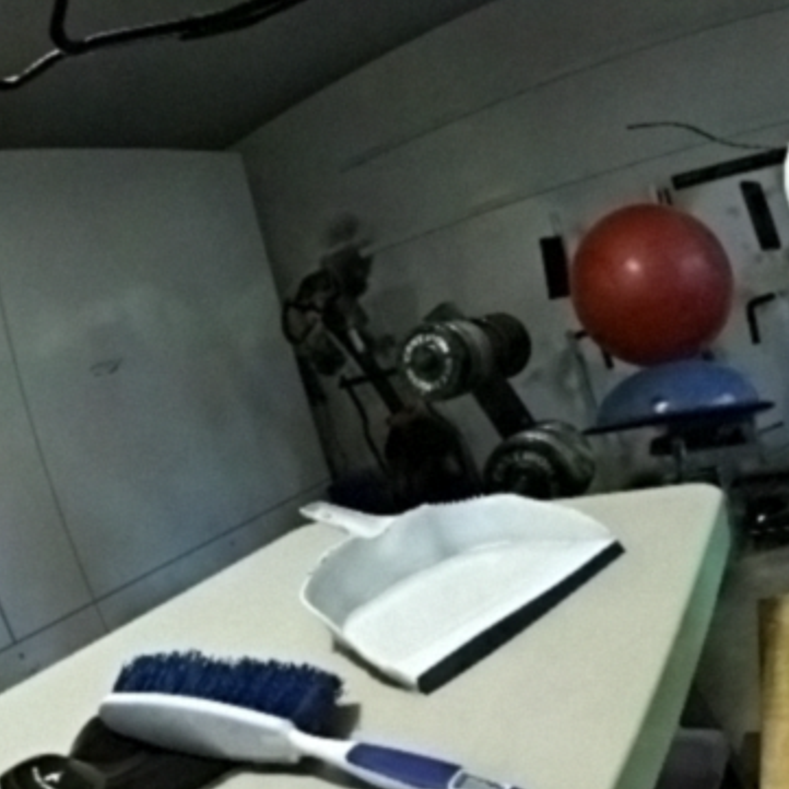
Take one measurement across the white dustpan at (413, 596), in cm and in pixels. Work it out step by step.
Physical size ≈ 22.0 cm
Edges: (301, 602), (576, 588)
Size in the image = sqrt((576 - 301)^2 + (602 - 588)^2) = 275 px
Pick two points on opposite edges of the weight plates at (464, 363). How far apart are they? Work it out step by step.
Physical size ≈ 12.3 cm
Edges: (458, 319), (468, 392)
Size in the image = sqrt((468 - 458)^2 + (392 - 319)^2) = 74 px
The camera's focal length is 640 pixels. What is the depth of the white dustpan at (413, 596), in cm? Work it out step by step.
Distance = focal length * physical size / size in the image = 640 * 22.0 / 275 = 51.2 cm
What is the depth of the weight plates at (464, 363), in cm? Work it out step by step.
Distance = focal length * physical size / size in the image = 640 * 12.3 / 74 = 106.4 cm
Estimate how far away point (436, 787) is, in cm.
27.1
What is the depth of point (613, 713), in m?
0.315
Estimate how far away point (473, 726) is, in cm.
34.2
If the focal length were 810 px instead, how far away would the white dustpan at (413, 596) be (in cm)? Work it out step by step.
Distance = focal length * physical size / size in the image = 810 * 22.0 / 275 = 64.8 cm
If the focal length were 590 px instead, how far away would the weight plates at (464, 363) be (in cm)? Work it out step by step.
Distance = focal length * physical size / size in the image = 590 * 12.3 / 74 = 98.1 cm
